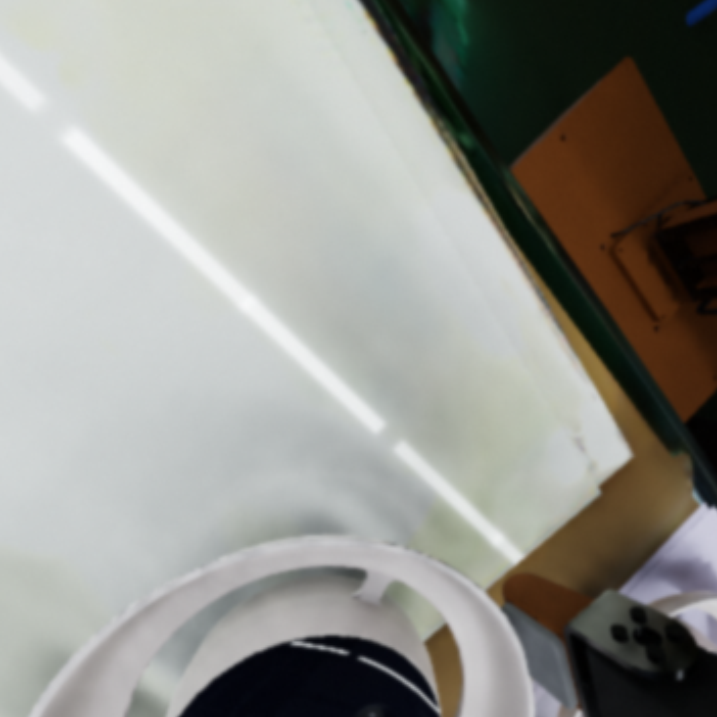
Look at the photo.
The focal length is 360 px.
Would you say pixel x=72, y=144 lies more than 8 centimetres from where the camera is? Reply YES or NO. YES
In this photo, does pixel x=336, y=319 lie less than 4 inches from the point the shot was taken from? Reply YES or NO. NO
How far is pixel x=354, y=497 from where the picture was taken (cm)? 14
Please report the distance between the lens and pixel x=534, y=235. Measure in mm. 159
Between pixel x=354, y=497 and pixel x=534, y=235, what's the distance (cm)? 14
